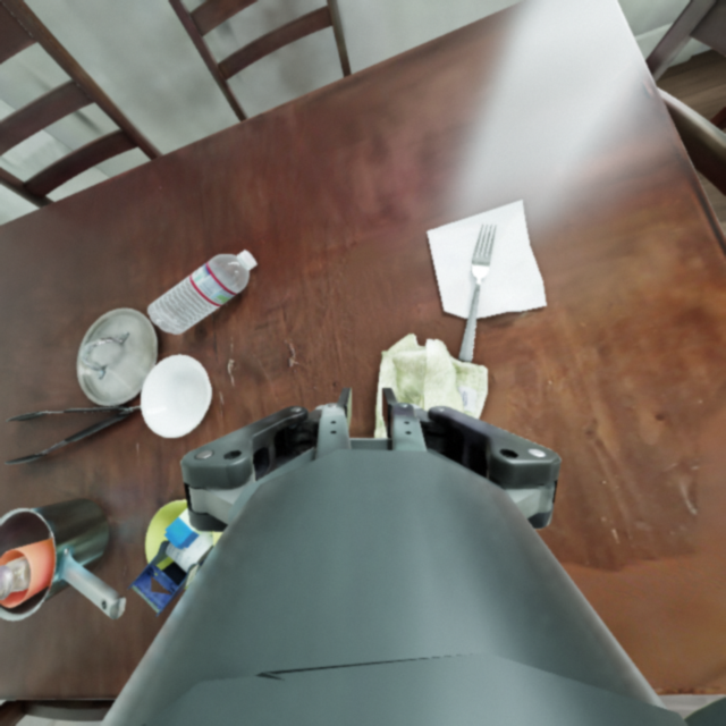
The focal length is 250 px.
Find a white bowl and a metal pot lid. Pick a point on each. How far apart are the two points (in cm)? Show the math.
White bowl: at (171, 390), depth: about 46.0 cm
Metal pot lid: at (126, 337), depth: about 48.7 cm
Difference across the image: about 14.6 cm
Depth difference = 48.7 - 46.0 = 2.7 cm
Distance = sqrt(difference across the image^2 + depth difference^2) = sqrt(14.6^2 + 2.7^2) = 14.8 cm
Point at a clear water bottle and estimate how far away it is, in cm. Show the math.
Position in the image: (227, 271)
Edges: (158, 325), (243, 261)
Size in the image = sqrt((243 - 158)^2 + (325 - 261)^2) = 106 px
True size: about 17.8 cm
Distance from the camera = focal length * true size / size in the image = 250 * 17.8 / 106 = 42.0 cm
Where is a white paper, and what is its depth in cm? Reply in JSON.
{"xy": [498, 295], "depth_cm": 37.2}
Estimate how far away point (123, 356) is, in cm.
48.3
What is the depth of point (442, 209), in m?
0.41
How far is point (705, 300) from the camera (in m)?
0.33
